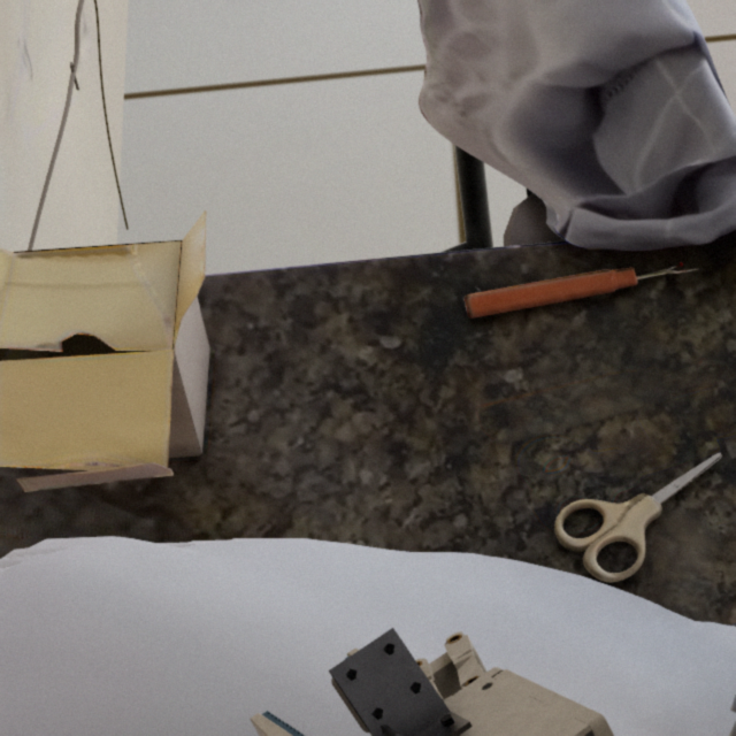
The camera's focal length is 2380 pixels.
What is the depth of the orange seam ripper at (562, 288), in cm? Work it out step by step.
True size: about 12.4 cm
Edge pixels: (465, 306), (671, 269)
Size in the image = sqrt((671 - 465)^2 + (306 - 269)^2) = 209 px
Distance = focal length * true size / size in the image = 2380 * 12.4 / 209 = 141.2 cm
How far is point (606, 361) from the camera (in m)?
1.388
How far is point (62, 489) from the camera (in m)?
1.376
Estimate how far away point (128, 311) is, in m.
1.320
